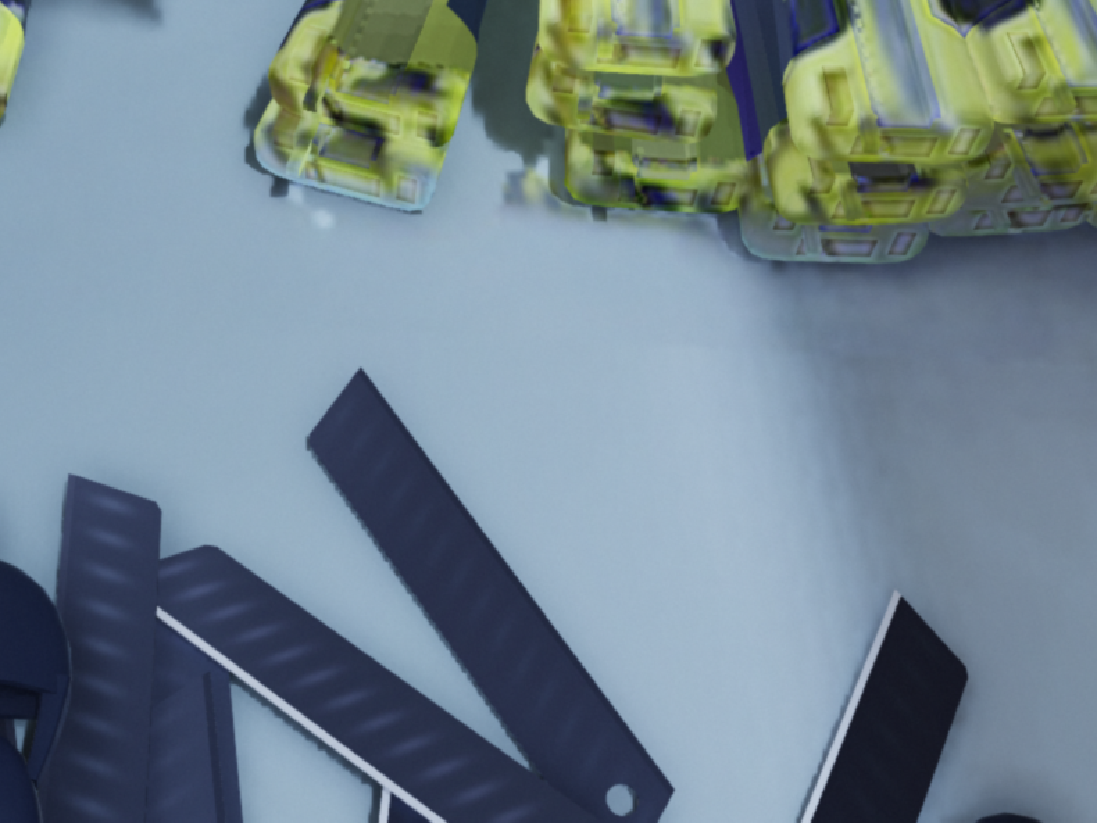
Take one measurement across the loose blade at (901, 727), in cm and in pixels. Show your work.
Actual span ≈ 1.7 cm
Edges: (848, 706), (943, 744)
Apparent span = √((943 - 848)² + (744 - 706)²) = 102 px
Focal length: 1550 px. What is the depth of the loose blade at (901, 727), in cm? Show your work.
Distance = focal length · actual span / apparent span = 1550 · 1.7 / 102 = 25.8 cm
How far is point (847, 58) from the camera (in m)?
0.30
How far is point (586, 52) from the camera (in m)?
0.30
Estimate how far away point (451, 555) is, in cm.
27.5
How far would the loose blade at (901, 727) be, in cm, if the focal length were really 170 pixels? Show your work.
Distance = focal length · actual span / apparent span = 170 · 1.7 / 102 = 2.8 cm
